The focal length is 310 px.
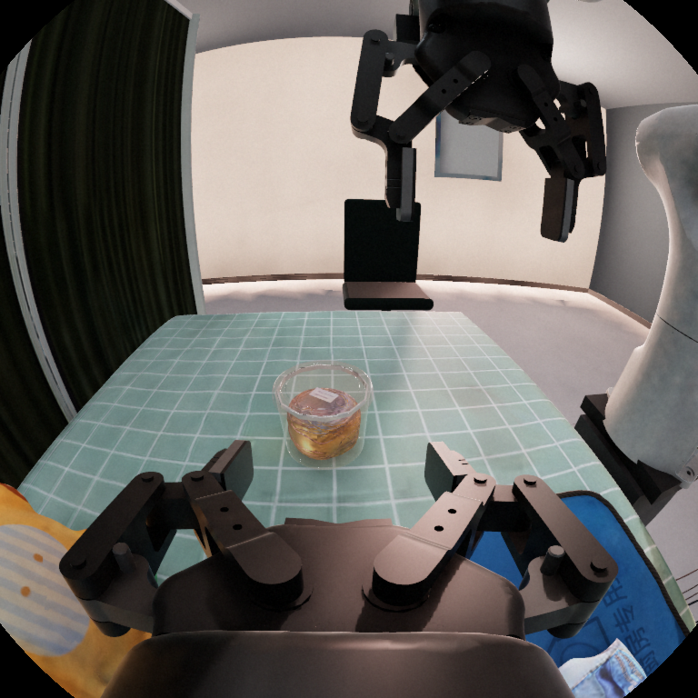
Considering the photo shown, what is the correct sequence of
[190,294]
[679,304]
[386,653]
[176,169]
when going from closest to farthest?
1. [386,653]
2. [679,304]
3. [176,169]
4. [190,294]

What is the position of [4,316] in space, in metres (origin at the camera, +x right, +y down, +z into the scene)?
(-0.638, -0.060, 0.303)

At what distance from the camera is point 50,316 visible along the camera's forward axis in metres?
0.43

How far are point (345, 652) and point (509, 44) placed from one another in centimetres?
21.4

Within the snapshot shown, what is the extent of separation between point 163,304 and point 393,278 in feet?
3.97

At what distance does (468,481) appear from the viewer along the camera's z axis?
96mm

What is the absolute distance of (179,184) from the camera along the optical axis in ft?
2.82

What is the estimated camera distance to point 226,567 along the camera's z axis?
0.06 m

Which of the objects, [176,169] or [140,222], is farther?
[176,169]

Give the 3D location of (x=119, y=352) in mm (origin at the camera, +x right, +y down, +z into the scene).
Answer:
(-628, 9, 674)

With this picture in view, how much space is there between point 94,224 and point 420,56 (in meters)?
0.80

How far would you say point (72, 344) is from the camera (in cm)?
49.9

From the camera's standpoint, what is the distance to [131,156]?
0.59 m

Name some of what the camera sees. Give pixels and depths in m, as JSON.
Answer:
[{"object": "clear round tub", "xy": [303, 440], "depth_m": 0.235}, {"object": "office chair", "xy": [393, 264], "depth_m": 1.648}]

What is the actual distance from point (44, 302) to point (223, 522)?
2.325 ft

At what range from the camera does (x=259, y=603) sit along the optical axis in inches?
1.76

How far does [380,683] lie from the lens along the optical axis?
15mm

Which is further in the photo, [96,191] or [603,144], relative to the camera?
[96,191]
